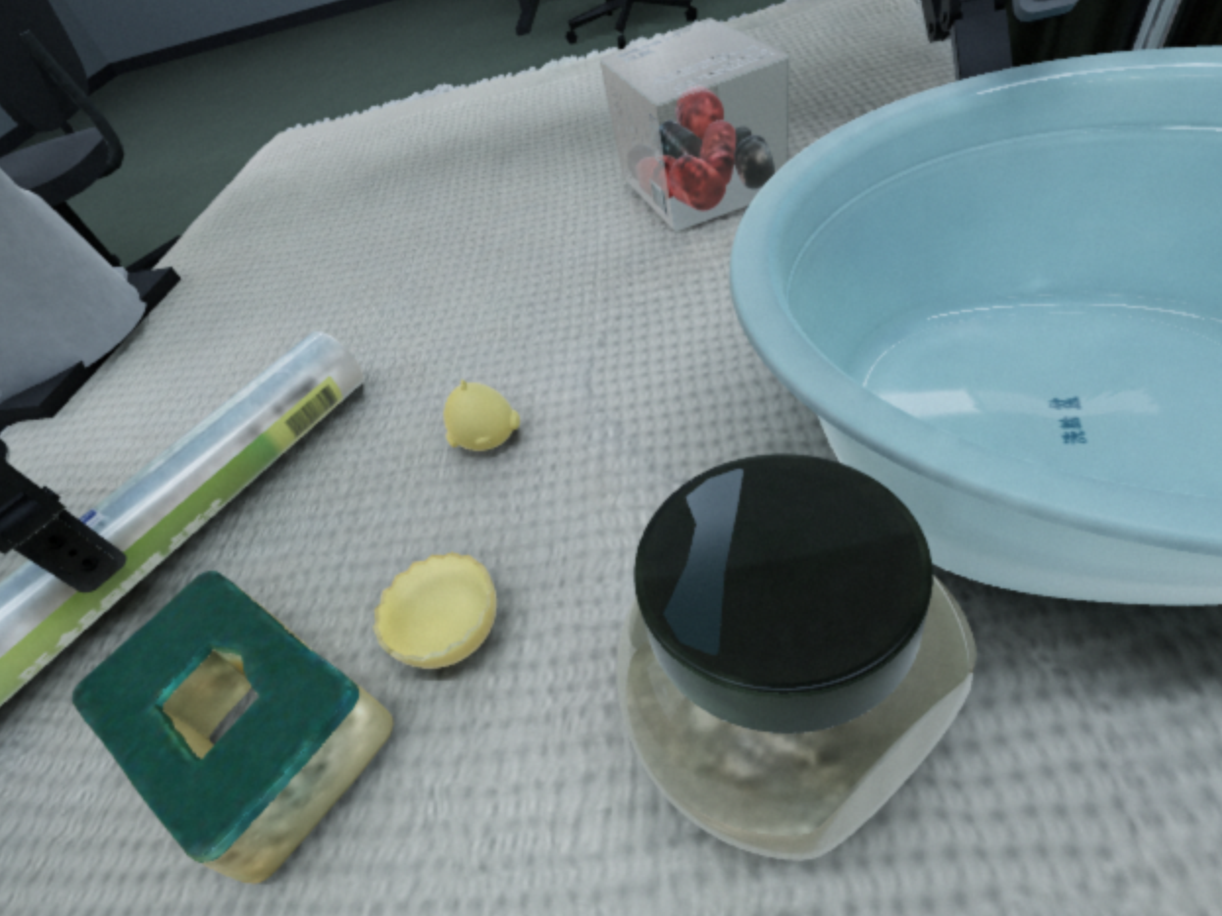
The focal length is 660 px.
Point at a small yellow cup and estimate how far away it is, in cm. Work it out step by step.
Location: (444, 628)
Opposite edges: (392, 655), (483, 565)
Size in pixels = √((483 − 392)² + (655 − 565)²) = 128 px
Physical size ≈ 4.7 cm
Depth = focal length × physical size ÷ size in pixels = 660 × 4.7 ÷ 128 = 24.2 cm
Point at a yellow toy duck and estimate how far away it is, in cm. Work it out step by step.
Location: (483, 410)
Opposite edges: (443, 409), (519, 426)
Size in pixels = √((519 − 443)² + (426 − 409)²) = 78 px
Physical size ≈ 3.7 cm
Depth = focal length × physical size ÷ size in pixels = 660 × 3.7 ÷ 78 = 31.3 cm
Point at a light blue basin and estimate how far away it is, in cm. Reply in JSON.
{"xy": [964, 285], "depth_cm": 32.0}
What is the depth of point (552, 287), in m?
0.427
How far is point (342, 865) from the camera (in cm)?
22.1
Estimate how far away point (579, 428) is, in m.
0.333
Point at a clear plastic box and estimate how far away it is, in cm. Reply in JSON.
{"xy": [677, 93], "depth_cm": 37.4}
